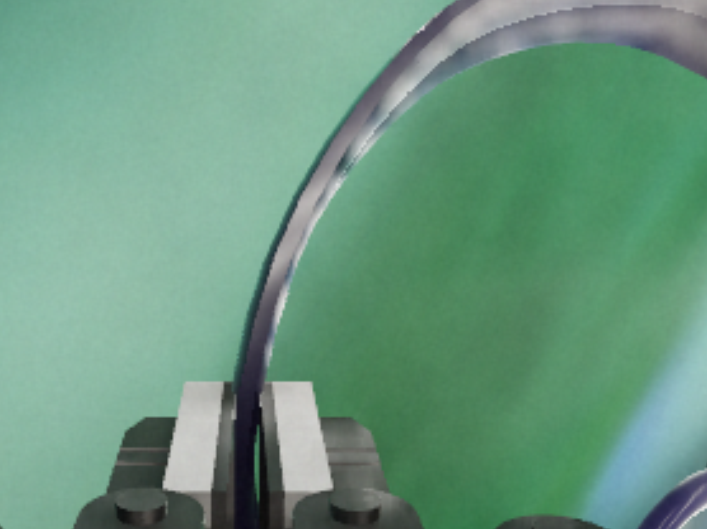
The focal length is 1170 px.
In this image, the depth of the spot at (192,326) is roughly 26.0 centimeters.
distance from the spot at (161,156) to the spot at (311,370) is roughly 6.3 centimeters
In the depth comparison of the spot at (138,222) and the spot at (240,428), the closer one is the spot at (240,428).
The z-distance from the camera to the spot at (565,24) is 19.0 centimeters.
Measured from the camera, the closer of the spot at (47,41) and the spot at (311,370) is the spot at (47,41).
The picture puts the spot at (161,156) at a depth of 25.2 centimeters.
The spot at (565,24) and the spot at (138,222) are 10.4 centimeters apart.
Straight-line distance, the spot at (192,326) to the spot at (47,41): 7.0 centimeters.
